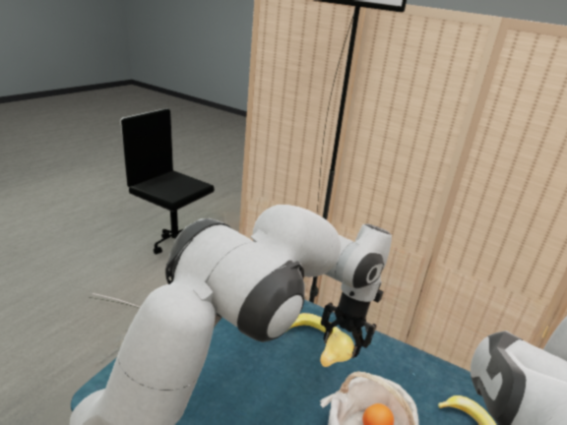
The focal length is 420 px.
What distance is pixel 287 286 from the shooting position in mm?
537

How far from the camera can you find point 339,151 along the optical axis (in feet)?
5.92

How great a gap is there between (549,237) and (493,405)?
125.7 cm

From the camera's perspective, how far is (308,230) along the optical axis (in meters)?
0.62

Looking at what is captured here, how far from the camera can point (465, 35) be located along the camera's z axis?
4.684ft

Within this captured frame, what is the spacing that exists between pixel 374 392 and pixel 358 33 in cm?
128.2

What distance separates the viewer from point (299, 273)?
0.58 m

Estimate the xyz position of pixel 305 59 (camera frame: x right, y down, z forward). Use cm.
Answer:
(9.6, -65.0, 176.2)

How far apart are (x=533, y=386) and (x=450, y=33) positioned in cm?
138.0

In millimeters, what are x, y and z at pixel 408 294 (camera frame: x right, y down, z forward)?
(581, 383, 1900)

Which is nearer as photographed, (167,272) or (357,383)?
(167,272)

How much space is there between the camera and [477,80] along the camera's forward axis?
144.6 centimetres

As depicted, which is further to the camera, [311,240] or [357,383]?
[357,383]

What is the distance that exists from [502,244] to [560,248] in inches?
7.66

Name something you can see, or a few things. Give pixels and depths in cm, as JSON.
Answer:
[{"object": "yellow banana", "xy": [471, 405], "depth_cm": 110.4}, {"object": "yellow fruit", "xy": [344, 347], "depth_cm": 103.2}, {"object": "lamp stand", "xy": [360, 3], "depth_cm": 120.5}]

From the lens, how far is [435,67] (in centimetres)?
151.6

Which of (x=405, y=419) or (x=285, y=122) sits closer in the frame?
(x=405, y=419)

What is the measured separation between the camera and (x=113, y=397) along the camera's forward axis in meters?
0.54
